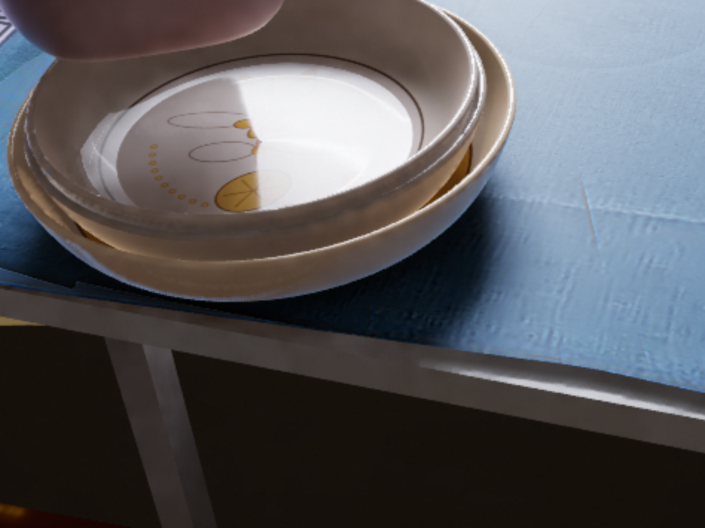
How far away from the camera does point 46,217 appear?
0.487 metres

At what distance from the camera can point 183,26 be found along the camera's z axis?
0.498m

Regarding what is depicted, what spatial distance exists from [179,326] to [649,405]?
0.178 metres

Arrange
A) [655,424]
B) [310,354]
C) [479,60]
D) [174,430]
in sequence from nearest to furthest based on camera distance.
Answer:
1. [655,424]
2. [310,354]
3. [479,60]
4. [174,430]

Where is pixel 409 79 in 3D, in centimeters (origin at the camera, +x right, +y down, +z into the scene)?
(2.5, -8.0, 57.3)

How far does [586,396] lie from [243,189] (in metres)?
0.166

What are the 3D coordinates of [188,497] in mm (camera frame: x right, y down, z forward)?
(-126, 180, 1007)

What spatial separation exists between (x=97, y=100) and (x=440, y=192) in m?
0.159

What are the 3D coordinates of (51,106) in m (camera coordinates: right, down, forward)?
(-0.124, -0.065, 0.548)

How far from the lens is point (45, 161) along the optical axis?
1.645 feet

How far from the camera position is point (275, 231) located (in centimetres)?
46.4

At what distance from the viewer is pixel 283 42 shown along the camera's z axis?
60.6 cm

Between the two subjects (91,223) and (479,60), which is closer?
(91,223)

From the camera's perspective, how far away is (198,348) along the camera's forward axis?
0.503 metres

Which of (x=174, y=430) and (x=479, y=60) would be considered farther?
(x=174, y=430)

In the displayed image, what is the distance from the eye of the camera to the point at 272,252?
47.3cm

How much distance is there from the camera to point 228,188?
52.8cm

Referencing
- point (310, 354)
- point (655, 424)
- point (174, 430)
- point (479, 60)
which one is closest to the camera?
point (655, 424)

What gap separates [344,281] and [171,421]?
1.675 feet

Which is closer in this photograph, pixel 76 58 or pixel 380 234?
pixel 380 234

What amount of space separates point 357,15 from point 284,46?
37 millimetres

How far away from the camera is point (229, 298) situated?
0.476 meters

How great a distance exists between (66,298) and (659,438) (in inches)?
9.14
